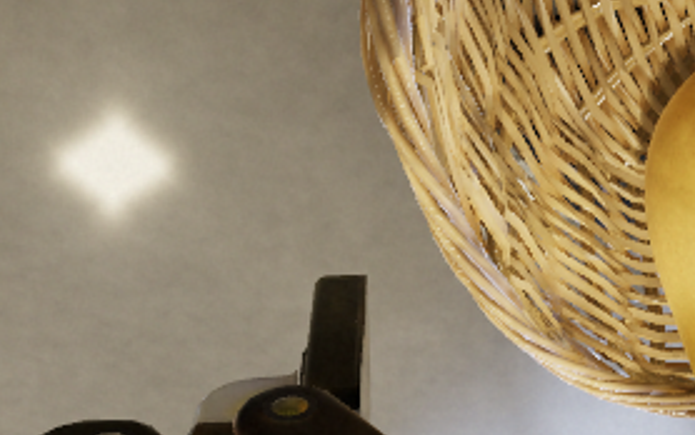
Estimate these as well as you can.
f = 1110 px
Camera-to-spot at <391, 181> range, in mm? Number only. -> 288
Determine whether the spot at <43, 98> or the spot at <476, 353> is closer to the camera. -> spot at <43, 98>
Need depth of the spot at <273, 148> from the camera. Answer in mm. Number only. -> 274
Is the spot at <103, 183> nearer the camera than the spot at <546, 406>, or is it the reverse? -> spot at <103, 183>
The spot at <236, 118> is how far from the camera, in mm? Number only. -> 265
